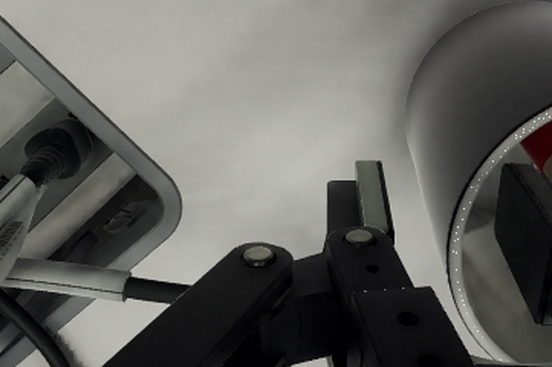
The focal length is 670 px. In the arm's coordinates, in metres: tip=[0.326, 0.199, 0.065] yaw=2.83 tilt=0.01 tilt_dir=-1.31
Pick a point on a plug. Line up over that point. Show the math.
Plug: at (52, 147)
Going straight down, the gripper lands at: (406, 103)
Gap right in the picture: about -0.135 m
Gap up in the picture: about -0.028 m
Picture right, in the arm's axes = (cos(yaw), sin(yaw)) = (cos(2.83), sin(2.83)) = (-0.952, 0.307)
Picture up, in the arm's axes = (-sin(yaw), cos(yaw)) = (-0.307, -0.952)
Move = gap right * picture right + gap up * picture up = -0.135 * (-0.952, 0.307) + (-0.028) * (-0.307, -0.952) = (0.137, -0.015) m
New position = tip + move = (0.326, 0.199) + (0.137, -0.015) = (0.463, 0.184) m
Length of the move = sqrt(0.137^2 + (-0.015)^2) = 0.138 m
Already lined up (within 0.02 m)? 0.138 >= 0.02, so no
